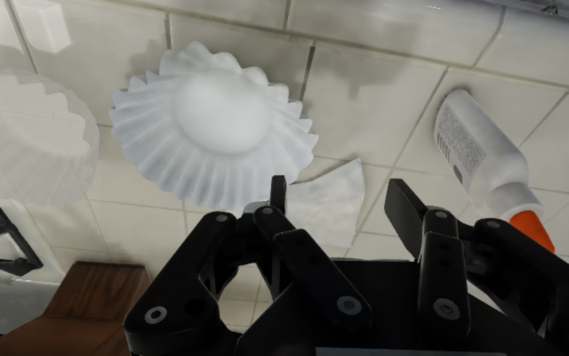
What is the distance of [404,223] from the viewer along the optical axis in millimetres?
147

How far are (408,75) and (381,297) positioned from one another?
0.215m

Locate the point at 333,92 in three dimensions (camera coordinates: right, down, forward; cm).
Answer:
(4.3, -7.4, 26.1)

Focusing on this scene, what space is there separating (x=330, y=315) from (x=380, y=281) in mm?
26

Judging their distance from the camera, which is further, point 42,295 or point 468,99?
point 42,295

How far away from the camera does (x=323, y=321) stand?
7.9 cm

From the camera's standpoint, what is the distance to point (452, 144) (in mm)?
246

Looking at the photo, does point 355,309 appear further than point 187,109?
No

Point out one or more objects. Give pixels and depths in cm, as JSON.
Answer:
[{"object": "white glue bottle", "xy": [477, 163], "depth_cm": 21.1}]

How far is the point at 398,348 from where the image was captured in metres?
0.073

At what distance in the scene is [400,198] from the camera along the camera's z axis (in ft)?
0.499

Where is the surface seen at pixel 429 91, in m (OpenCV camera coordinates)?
(0.125, -0.074, 0.259)

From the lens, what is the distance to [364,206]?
1.178 ft

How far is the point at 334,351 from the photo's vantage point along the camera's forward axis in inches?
2.73

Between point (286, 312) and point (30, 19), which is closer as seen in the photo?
point (286, 312)

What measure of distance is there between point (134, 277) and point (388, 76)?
0.417m

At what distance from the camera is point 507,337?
7.7cm

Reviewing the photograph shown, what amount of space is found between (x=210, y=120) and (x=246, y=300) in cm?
36.5
